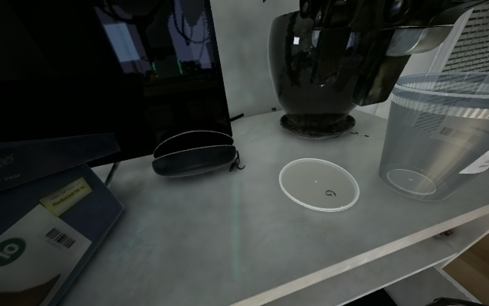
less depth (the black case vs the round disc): the round disc
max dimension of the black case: 16 cm
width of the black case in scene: 8 cm
